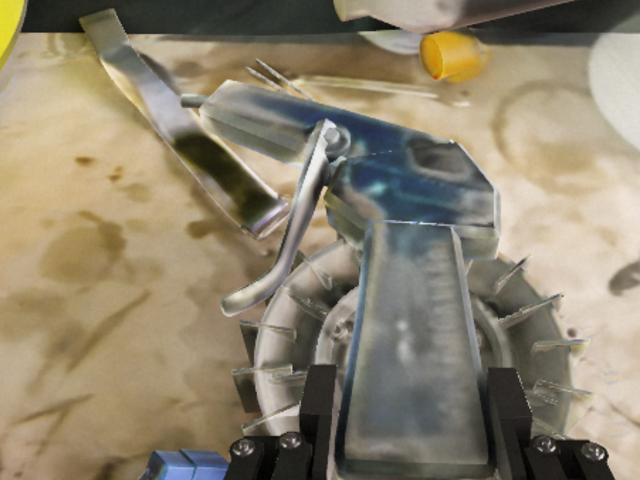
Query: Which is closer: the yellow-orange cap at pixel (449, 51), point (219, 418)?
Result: point (219, 418)
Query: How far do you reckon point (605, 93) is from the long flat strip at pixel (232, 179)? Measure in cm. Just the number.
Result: 23.9
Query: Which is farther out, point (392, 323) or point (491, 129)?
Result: point (491, 129)
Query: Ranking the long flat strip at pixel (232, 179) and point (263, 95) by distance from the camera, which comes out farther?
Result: long flat strip at pixel (232, 179)
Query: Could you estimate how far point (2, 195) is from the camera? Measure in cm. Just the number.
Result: 37.6
